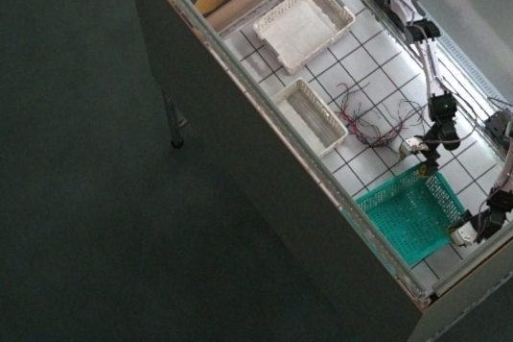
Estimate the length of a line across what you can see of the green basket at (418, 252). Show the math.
Actual size ≈ 26.6 cm
Opposite edges: (392, 178), (439, 248)
Size in pixels = sqrt((439 - 392)^2 + (248 - 178)^2) = 84 px
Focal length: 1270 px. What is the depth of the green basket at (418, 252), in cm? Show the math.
Distance from the camera = focal length * actual size / size in pixels = 1270 * 26.6 / 84 = 402.2 cm
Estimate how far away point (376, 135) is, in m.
4.22
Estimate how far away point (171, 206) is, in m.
4.90
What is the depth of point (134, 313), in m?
4.74
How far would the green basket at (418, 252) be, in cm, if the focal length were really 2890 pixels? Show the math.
Distance from the camera = focal length * actual size / size in pixels = 2890 * 26.6 / 84 = 915.2 cm
